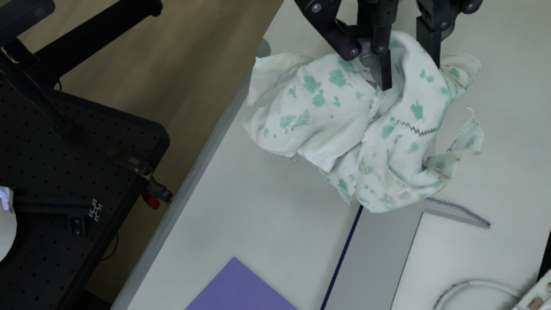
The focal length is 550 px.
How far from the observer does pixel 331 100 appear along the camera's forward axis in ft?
1.406

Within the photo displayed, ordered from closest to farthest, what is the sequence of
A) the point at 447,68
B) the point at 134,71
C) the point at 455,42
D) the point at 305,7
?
1. the point at 305,7
2. the point at 447,68
3. the point at 455,42
4. the point at 134,71

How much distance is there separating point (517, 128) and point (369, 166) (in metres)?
0.595

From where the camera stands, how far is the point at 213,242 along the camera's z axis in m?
0.908

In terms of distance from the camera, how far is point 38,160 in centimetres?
102.2

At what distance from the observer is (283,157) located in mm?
963

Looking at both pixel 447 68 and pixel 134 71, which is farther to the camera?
pixel 134 71

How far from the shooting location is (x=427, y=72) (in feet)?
1.190

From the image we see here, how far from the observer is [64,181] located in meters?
0.987

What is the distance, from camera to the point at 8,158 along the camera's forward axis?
1.037 metres

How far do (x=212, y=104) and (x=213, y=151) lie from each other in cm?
98.1

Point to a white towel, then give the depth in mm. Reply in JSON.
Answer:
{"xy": [306, 97], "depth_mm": 437}

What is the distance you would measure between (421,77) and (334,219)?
1.794 ft

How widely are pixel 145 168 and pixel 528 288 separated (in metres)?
0.628

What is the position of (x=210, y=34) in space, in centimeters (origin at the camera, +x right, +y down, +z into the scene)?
(-25.1, -46.7, 212.3)

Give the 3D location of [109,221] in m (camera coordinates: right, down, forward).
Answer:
(-0.282, 0.113, 0.933)

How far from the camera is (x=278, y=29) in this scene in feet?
3.641

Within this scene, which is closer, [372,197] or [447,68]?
[372,197]
